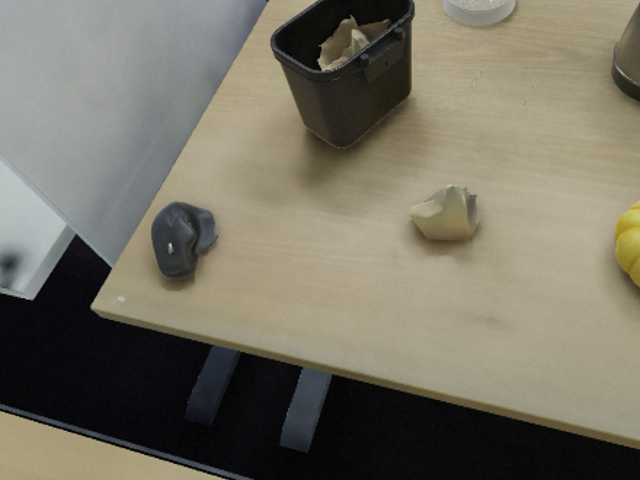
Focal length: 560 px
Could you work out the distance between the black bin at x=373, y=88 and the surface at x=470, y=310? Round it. Approx. 0.33 m.
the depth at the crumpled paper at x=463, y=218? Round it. Approx. 0.68 m.
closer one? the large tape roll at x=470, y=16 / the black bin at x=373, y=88 The black bin.
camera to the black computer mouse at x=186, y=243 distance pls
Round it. Approx. 0.74 m.
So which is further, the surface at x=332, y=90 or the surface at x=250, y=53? The surface at x=250, y=53.
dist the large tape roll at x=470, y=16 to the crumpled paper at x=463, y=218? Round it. Approx. 0.43 m.
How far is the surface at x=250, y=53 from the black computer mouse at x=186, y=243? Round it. Approx. 0.42 m.
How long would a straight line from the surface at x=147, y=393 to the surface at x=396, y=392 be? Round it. Approx. 0.68 m.
